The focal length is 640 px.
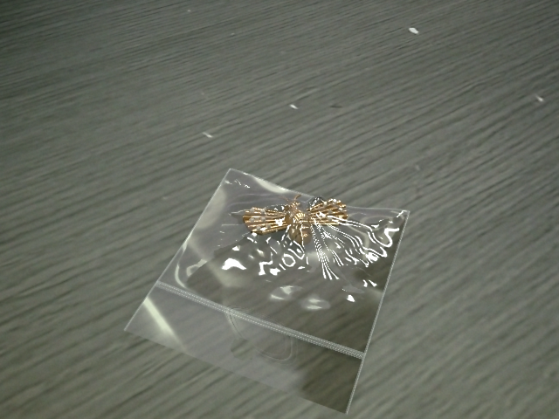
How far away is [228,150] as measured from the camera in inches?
8.27

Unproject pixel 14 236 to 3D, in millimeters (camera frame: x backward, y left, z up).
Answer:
(-177, 73, -7)

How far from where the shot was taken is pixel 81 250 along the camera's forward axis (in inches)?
6.89

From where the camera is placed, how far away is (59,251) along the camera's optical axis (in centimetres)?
17.4

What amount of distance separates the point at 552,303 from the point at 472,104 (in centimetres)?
9.2

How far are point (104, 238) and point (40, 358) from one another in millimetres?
40

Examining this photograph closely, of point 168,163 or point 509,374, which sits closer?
point 509,374

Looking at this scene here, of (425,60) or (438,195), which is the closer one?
(438,195)

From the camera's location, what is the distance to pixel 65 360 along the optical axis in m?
0.151

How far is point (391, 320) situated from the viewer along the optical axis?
16.6cm

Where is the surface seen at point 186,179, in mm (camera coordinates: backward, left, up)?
(-199, 29, 9)

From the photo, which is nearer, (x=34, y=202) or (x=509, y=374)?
(x=509, y=374)

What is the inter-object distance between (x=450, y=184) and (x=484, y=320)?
0.053m

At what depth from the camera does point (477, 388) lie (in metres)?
0.154

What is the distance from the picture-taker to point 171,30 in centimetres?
26.2

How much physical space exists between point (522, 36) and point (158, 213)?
0.611ft

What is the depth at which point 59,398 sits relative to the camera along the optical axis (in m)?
0.144
